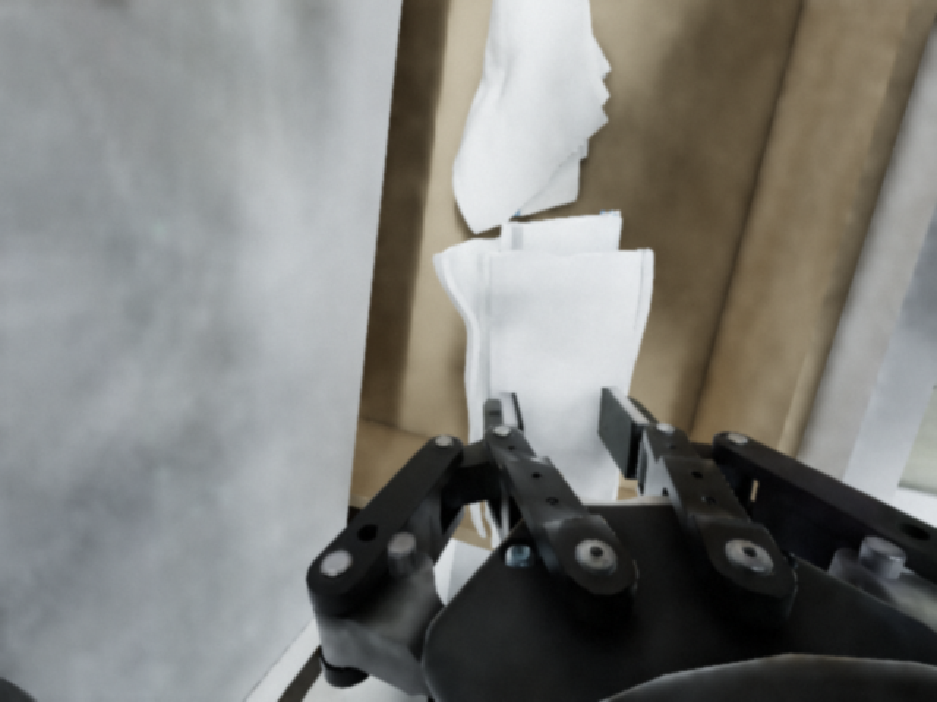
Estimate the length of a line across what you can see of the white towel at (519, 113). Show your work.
True span: about 10.4 cm
Endpoints: (473, 103), (595, 132)
Apparent span = sqrt((595 - 473)^2 + (132 - 103)^2) = 125 px
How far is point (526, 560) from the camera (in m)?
0.08
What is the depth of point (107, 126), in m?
0.09
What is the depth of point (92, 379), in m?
0.09
